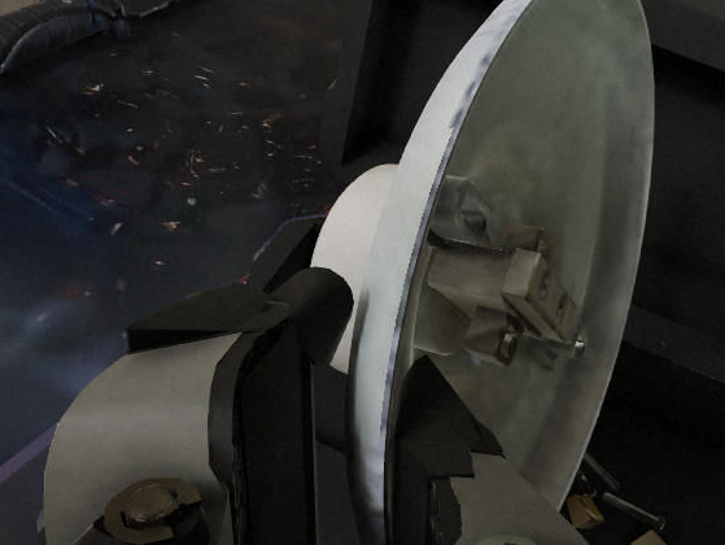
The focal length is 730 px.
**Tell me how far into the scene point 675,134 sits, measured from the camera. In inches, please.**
About 10.6 in.

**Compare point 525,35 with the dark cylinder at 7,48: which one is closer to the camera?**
Should be point 525,35.

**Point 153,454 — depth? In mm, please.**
79 mm.

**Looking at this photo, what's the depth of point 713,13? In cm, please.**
Maybe 21.3 cm.

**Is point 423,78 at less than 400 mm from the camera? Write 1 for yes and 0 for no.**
1

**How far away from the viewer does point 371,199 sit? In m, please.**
Roughly 0.158 m from the viewpoint.

